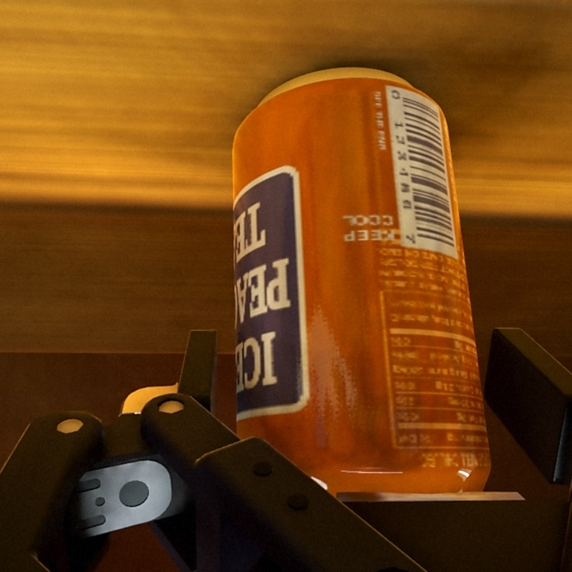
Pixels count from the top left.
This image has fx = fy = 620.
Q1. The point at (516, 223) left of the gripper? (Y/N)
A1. N

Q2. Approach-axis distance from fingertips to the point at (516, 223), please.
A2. around 8.8cm

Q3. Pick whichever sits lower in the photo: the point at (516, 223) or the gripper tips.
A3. the gripper tips

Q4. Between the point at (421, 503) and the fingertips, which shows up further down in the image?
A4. the point at (421, 503)

